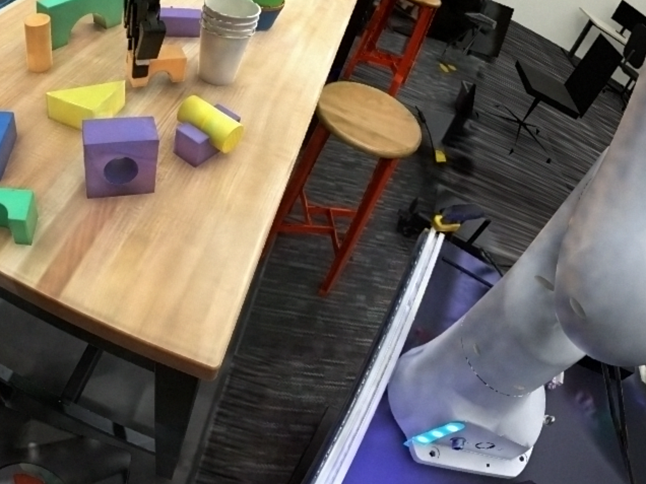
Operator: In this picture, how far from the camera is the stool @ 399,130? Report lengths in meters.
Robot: About 1.269 m.
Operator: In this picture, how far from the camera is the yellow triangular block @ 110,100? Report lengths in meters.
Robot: About 0.482 m.
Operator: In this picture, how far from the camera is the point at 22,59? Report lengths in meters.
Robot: About 0.517 m.
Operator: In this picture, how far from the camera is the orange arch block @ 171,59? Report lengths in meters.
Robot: About 0.536 m.
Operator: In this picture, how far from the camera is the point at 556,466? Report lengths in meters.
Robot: About 0.525 m.
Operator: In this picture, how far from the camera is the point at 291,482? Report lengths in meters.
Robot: About 1.129 m.
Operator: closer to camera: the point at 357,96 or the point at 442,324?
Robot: The point at 442,324.
